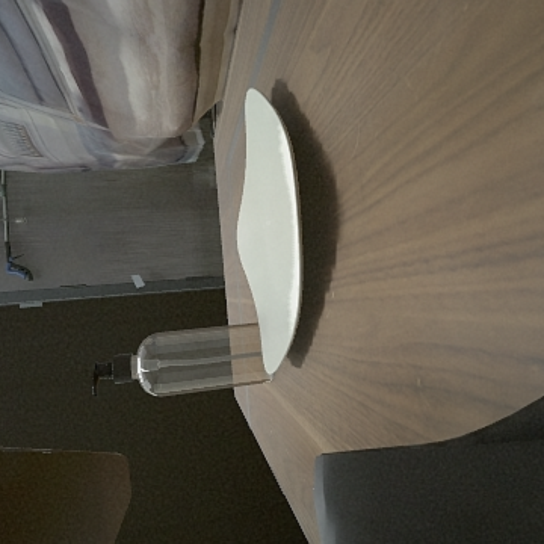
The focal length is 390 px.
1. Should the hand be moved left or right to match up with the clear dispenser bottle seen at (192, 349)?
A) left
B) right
A
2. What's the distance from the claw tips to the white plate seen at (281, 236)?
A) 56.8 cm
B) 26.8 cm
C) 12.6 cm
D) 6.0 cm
B
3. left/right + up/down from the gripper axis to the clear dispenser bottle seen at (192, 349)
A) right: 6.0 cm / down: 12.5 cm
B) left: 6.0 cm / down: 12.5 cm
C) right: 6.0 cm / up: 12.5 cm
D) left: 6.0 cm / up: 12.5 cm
B
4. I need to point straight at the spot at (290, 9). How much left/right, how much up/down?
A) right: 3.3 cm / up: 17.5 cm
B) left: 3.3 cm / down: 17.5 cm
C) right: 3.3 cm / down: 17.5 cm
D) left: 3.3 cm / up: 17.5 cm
A
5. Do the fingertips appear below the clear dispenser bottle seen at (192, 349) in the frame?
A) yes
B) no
A
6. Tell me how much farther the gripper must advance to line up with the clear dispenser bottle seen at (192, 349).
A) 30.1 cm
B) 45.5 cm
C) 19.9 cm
A
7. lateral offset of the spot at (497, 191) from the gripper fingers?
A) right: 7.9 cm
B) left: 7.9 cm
A
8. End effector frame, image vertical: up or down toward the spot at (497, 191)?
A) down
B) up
B
